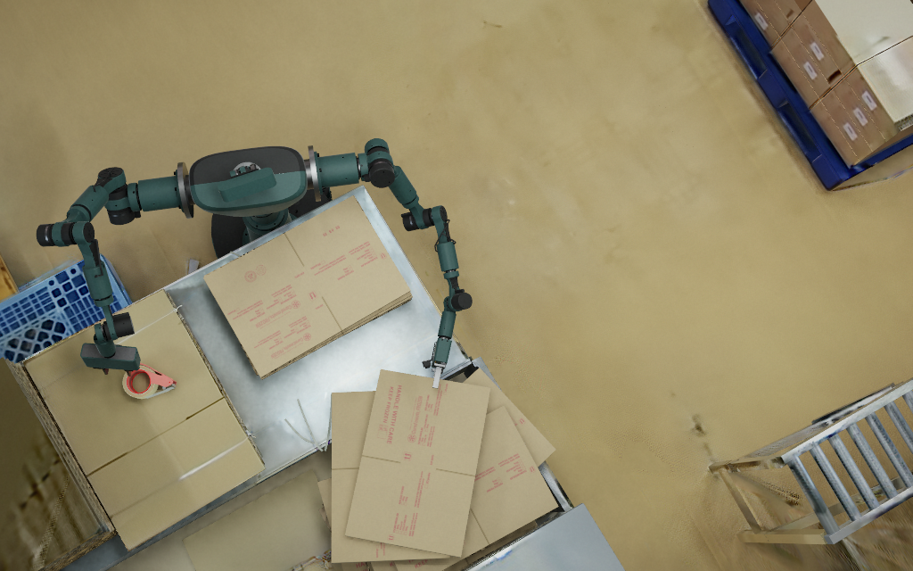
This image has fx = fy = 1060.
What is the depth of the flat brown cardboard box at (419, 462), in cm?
335.5
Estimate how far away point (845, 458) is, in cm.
346.5
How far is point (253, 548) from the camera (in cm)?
365.8
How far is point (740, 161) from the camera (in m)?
4.562
